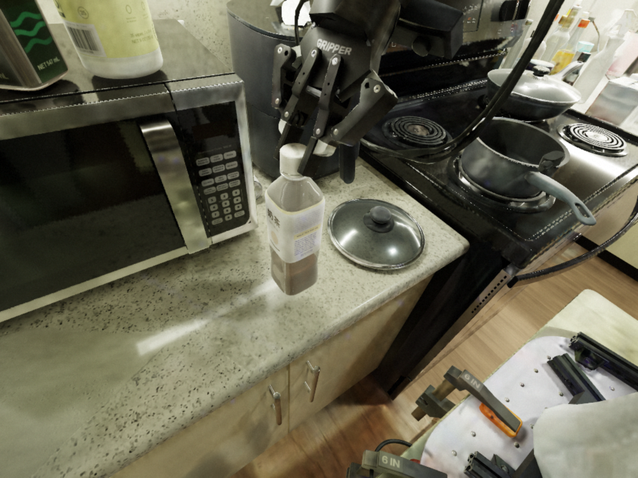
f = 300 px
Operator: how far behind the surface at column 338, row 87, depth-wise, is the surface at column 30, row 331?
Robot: Approx. 15.7 centimeters.
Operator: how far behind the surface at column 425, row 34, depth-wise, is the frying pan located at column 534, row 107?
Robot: Approx. 56.0 centimeters.
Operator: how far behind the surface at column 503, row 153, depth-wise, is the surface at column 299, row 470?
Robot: Approx. 29.3 centimeters.
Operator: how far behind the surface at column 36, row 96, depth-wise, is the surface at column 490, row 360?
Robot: Approx. 103.0 centimeters.
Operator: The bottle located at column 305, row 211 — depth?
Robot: Approx. 31.8 centimeters.
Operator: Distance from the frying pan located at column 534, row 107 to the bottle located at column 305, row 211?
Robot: Approx. 88.3 centimeters.
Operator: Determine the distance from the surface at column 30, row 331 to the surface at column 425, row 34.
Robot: Approx. 61.2 centimeters.
